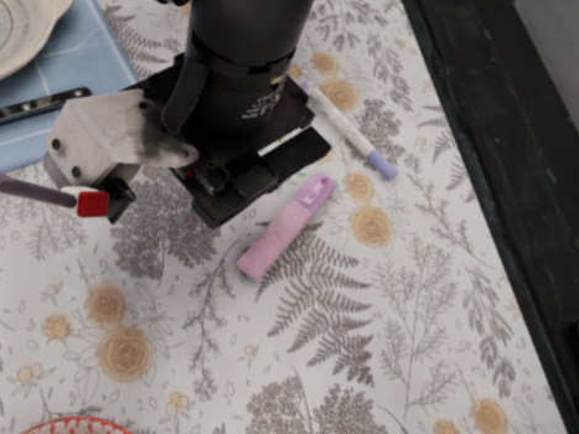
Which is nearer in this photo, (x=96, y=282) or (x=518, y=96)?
(x=96, y=282)

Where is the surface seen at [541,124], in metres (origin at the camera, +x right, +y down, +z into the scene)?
(0.260, -0.097, 0.576)

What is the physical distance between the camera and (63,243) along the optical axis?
38.1cm

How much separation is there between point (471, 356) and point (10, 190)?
1.237ft

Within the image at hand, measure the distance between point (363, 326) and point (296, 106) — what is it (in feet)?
0.648

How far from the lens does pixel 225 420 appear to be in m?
0.358

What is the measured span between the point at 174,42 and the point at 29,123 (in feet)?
0.551

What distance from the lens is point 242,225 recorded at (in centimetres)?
43.1

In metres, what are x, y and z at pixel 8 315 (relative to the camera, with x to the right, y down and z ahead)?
(-0.208, 0.073, 0.347)

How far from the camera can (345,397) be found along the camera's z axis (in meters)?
0.389

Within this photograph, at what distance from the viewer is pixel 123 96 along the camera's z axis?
0.279m

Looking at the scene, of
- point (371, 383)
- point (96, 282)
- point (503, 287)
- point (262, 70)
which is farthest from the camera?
point (503, 287)

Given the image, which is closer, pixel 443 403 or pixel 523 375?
pixel 443 403

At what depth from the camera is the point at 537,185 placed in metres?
0.537

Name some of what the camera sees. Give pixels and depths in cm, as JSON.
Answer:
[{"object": "pink highlighter pen", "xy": [260, 252], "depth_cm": 40.7}, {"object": "white pen", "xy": [356, 135], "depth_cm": 49.1}]

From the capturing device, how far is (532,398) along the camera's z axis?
0.430m

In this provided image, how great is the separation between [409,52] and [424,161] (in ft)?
0.461

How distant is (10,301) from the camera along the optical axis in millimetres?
351
